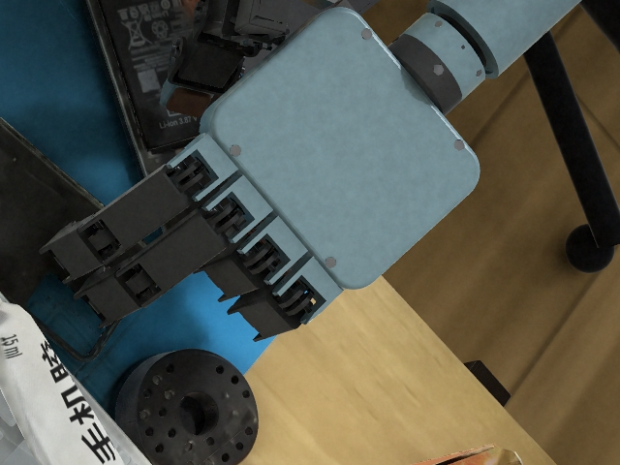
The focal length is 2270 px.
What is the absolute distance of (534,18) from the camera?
1.056 meters

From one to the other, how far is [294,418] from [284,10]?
0.248 meters

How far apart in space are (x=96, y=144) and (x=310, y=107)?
15.4cm

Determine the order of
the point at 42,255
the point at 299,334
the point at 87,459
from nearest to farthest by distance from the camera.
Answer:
the point at 87,459 → the point at 42,255 → the point at 299,334

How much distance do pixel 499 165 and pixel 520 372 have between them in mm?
207

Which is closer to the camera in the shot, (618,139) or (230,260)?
(230,260)

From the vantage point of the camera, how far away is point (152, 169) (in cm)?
114.7

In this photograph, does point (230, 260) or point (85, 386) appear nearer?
point (230, 260)

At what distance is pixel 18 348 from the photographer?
1.007m

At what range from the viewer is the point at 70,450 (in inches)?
40.22

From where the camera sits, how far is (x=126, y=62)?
114.9 cm

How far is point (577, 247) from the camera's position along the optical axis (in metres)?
2.247

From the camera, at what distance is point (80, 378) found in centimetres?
111.4

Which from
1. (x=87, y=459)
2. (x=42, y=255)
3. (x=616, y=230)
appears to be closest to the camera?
(x=87, y=459)

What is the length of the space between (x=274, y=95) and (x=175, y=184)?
0.060 meters

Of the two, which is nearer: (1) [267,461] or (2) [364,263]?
(2) [364,263]

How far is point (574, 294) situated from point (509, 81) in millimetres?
224

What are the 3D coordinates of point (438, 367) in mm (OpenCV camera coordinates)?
(69, 73, 1230)

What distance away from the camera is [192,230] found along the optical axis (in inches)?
40.50

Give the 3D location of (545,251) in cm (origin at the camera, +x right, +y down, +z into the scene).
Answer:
(23.5, 1.9, 226.9)

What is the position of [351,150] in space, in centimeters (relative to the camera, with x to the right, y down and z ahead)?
(1.9, -3.7, 103.7)

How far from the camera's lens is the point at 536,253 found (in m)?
2.262

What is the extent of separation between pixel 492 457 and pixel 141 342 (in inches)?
7.24
